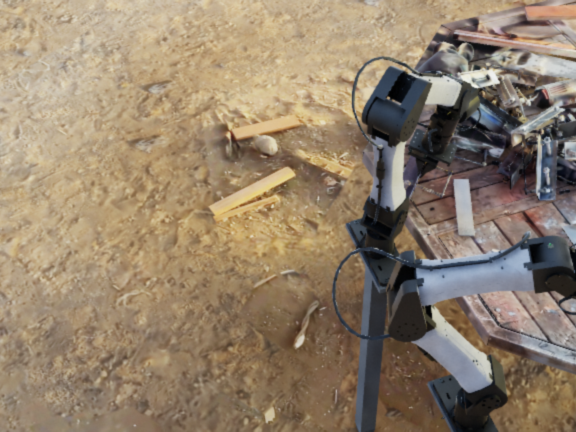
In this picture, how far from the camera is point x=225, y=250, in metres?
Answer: roughly 3.15 m
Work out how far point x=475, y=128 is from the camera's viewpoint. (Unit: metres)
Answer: roughly 2.40 m
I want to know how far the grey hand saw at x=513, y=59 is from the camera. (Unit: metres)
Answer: roughly 2.68 m
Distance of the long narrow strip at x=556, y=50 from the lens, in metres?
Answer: roughly 2.69 m
